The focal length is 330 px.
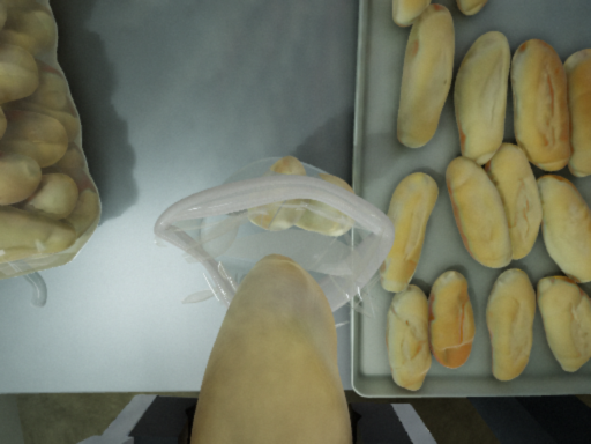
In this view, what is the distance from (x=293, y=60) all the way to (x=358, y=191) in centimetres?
17.9

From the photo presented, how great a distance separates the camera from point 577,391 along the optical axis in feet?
1.565

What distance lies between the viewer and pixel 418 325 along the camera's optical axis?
0.440 m

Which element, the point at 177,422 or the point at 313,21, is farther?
the point at 313,21

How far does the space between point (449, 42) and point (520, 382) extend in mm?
474

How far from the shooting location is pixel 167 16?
0.397 metres

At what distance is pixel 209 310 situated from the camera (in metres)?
0.470

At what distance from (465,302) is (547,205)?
0.521 feet

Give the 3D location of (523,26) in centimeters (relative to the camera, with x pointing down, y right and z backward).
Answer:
(-23.6, 27.5, -40.4)

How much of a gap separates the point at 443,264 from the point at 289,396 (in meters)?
0.449

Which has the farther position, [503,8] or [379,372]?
[379,372]

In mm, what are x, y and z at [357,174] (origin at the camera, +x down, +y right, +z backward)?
(-59, 76, -412)

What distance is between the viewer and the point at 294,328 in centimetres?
8.2

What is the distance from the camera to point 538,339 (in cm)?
48.5

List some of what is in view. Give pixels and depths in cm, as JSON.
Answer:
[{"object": "clear plastic bag", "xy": [366, 245], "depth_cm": 25.0}]

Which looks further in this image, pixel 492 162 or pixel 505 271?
pixel 505 271

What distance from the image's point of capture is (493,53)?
1.211 feet

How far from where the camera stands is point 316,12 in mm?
399
